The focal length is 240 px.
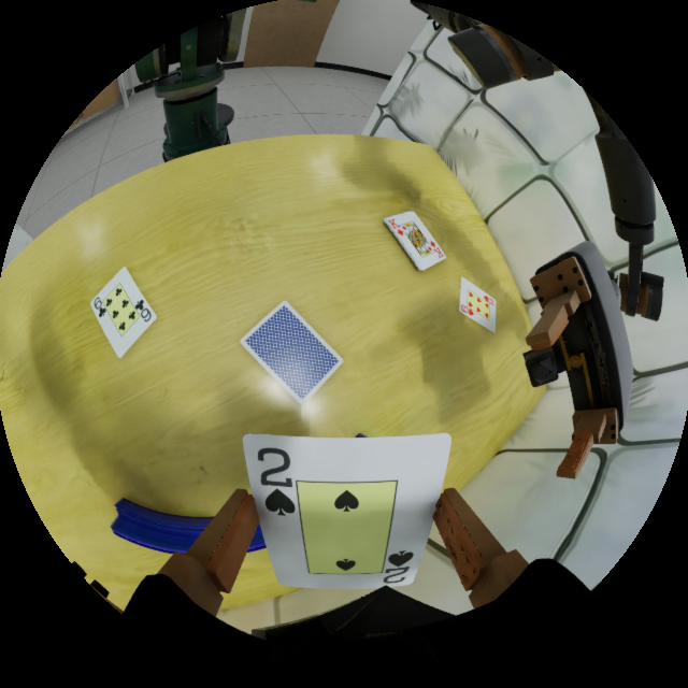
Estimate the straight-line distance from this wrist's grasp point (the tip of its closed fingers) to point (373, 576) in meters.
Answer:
0.045

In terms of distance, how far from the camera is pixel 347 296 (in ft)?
0.854

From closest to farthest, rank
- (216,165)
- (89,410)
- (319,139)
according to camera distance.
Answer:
(89,410), (216,165), (319,139)

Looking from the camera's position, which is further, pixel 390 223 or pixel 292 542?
pixel 390 223

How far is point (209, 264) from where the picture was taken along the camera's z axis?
21.7cm

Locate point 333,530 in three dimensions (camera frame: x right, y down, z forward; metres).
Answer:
(-0.004, 0.064, 0.066)

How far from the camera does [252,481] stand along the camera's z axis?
64 mm

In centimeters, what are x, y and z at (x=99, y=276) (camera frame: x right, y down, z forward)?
(-28.4, -7.8, 16.9)

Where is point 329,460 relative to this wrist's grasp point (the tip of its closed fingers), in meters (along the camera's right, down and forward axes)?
(-0.005, -0.023, -0.003)

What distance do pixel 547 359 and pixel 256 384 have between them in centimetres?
24.6

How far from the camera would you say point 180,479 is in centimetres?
17.1

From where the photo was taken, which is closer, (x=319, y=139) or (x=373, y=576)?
(x=373, y=576)

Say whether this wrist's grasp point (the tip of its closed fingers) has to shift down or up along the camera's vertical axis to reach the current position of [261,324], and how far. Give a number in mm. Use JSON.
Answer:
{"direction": "up", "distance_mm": 75}

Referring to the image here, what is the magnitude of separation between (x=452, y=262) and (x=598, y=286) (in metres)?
0.252

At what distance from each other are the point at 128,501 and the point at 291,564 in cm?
22.8

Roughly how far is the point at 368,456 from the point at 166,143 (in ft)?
1.945

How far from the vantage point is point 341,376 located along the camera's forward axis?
0.242m

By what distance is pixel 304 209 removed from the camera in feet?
0.867

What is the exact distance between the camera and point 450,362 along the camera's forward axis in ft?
0.954

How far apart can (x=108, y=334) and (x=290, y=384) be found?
0.210 meters

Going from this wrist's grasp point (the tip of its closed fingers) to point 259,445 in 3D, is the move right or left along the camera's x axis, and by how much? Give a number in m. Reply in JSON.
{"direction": "left", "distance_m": 0.025}

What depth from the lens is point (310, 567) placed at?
0.222 feet

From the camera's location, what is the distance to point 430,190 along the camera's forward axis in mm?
353

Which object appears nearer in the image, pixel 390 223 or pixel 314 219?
pixel 314 219

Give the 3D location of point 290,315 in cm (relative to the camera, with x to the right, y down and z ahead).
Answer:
(-5.3, -2.8, 23.4)

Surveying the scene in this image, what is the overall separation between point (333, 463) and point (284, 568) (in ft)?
0.207

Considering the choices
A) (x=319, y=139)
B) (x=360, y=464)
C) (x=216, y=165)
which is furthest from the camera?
(x=319, y=139)
